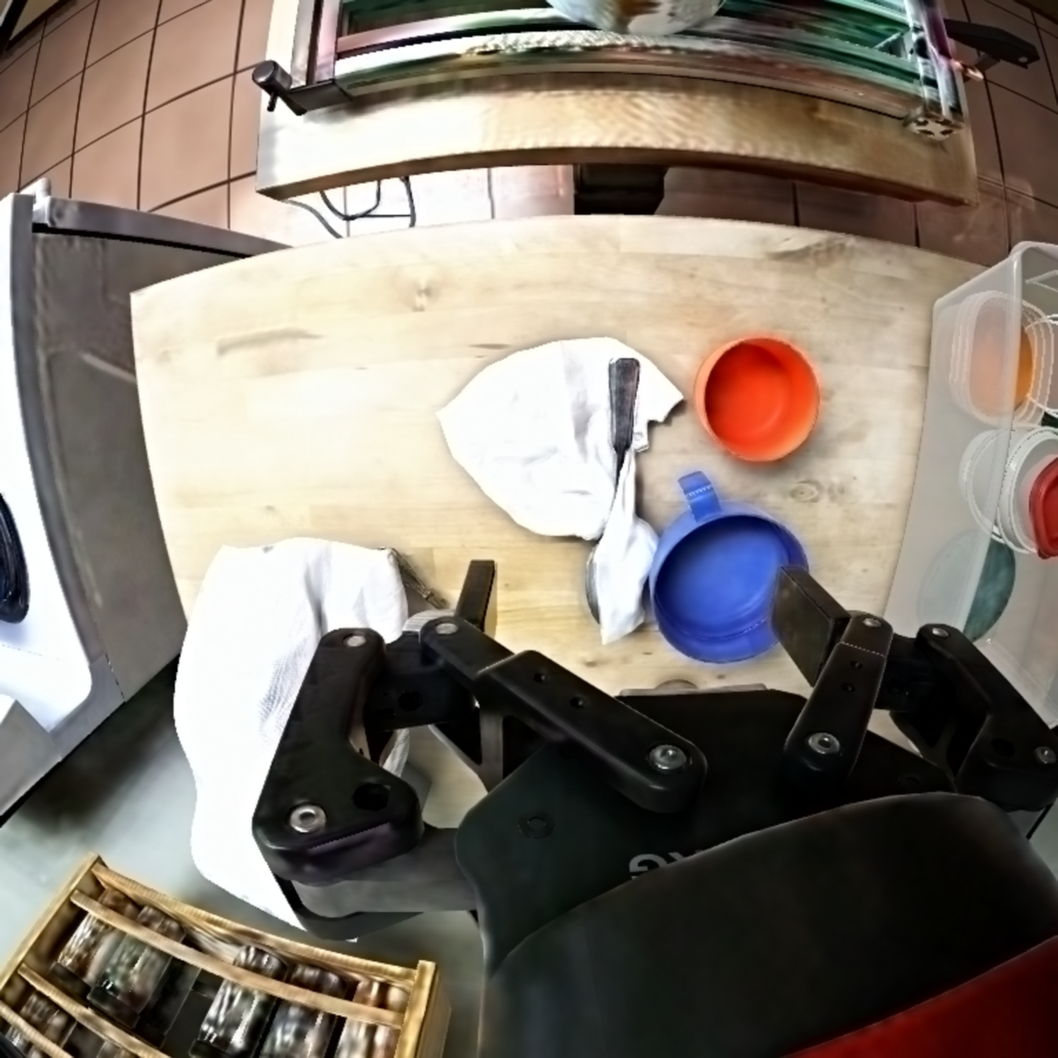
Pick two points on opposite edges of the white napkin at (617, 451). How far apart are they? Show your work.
True size ≈ 12.3 cm
Endpoints: (524, 527), (670, 410)
Apparent size = √((670 - 524)² + (527 - 410)²) = 187 px
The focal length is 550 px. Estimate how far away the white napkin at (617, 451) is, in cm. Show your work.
Depth = focal length · true size / apparent size = 550 · 12.3 / 187 = 36.2 cm
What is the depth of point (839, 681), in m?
0.085
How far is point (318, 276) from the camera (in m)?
0.332
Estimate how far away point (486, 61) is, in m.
0.285
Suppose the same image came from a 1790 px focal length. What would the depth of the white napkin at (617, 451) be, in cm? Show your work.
Depth = focal length · true size / apparent size = 1790 · 12.3 / 187 = 117.7 cm
